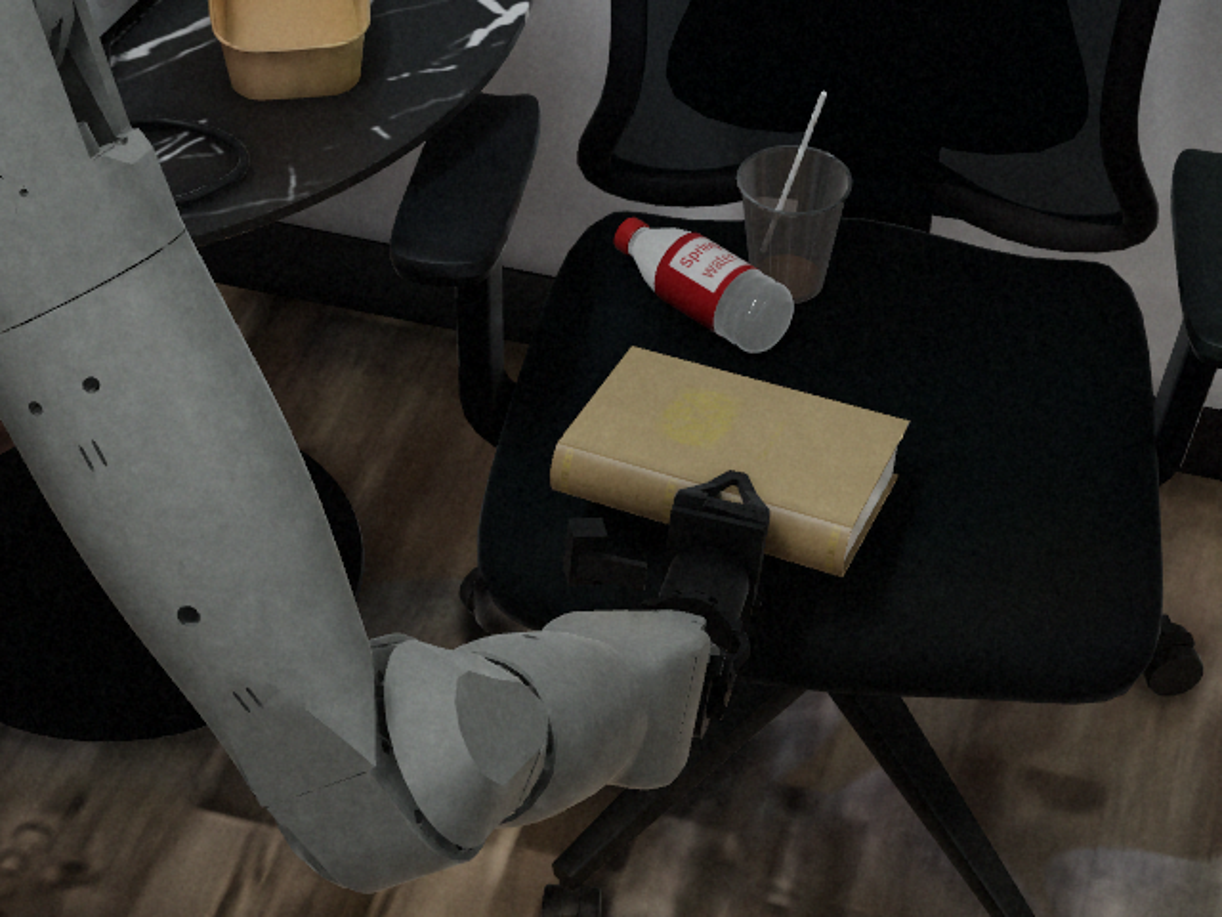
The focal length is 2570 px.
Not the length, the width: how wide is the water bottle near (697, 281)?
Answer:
It measures about 6 cm.
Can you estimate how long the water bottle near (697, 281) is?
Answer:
About 16 cm, I think.
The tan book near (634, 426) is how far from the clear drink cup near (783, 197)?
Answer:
That's roughly 32 cm.
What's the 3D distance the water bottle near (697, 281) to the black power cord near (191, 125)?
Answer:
Around 45 cm.
